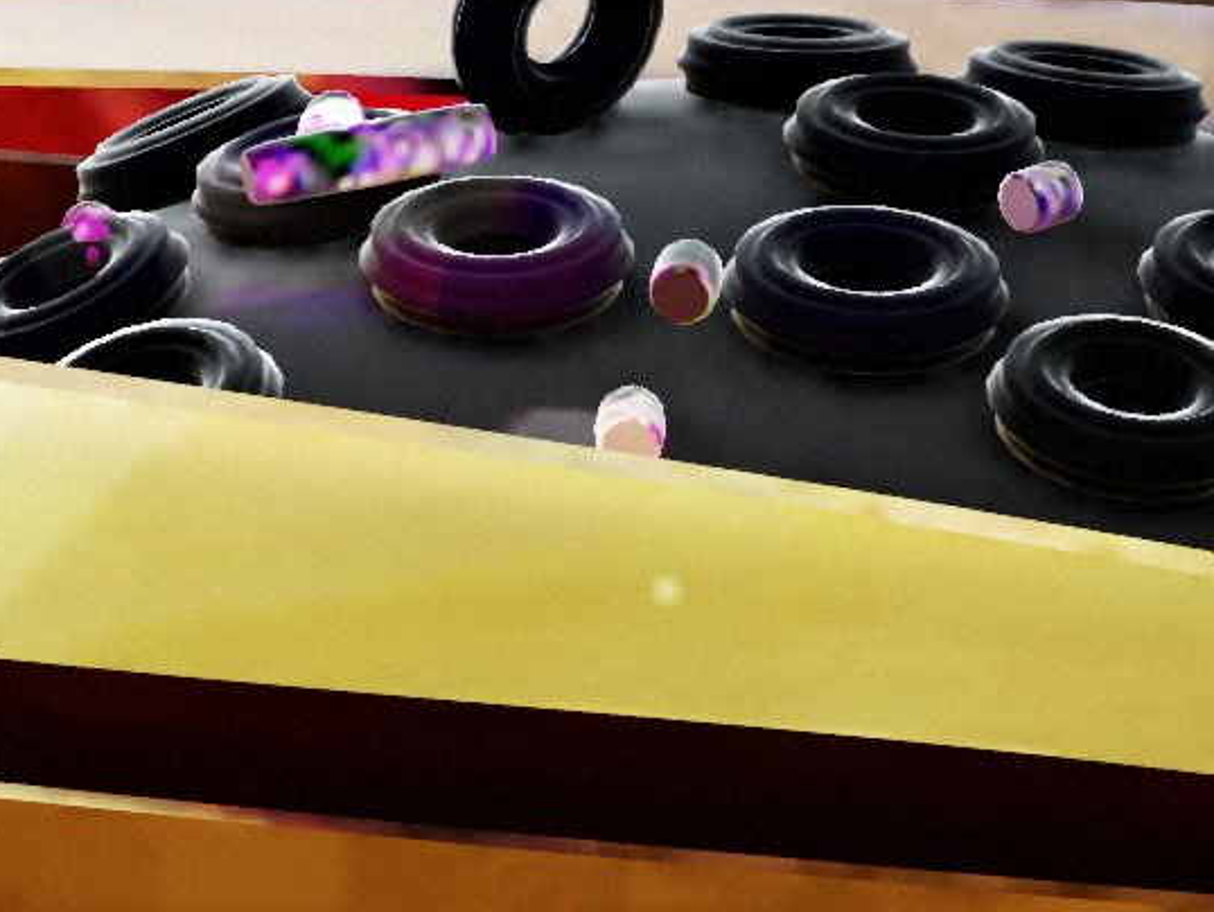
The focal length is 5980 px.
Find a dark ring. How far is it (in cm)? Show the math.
Position in the image: (946, 168)
Edges: (785, 142), (1040, 142)
Span in pixels = 1040 - 785 = 255 px
Actual span ≈ 5.1 cm
Depth = focal length * actual span / span in pixels = 5980 * 5.1 / 255 = 119.6 cm
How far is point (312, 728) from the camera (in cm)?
110.1
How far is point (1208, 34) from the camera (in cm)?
137.8
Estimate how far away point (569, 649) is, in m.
1.033
